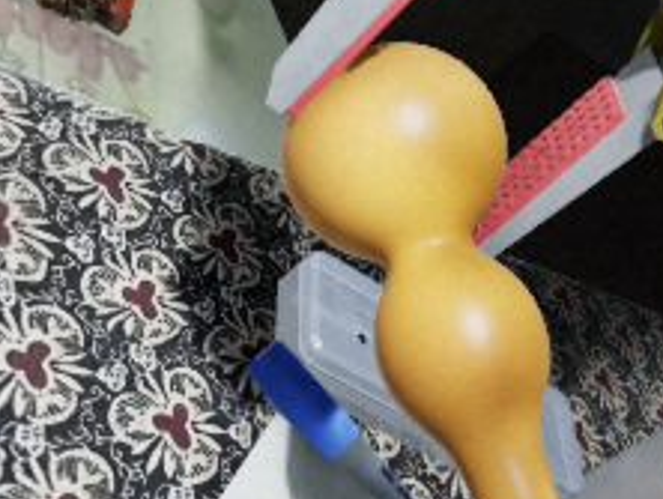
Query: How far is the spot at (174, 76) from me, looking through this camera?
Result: 688 mm
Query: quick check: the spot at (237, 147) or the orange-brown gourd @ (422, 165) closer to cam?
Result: the orange-brown gourd @ (422, 165)
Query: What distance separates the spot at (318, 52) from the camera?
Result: 274 mm
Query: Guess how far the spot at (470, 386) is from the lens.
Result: 267 mm
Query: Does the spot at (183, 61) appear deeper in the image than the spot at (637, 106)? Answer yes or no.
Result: yes
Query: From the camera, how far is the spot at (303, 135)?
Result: 283 mm
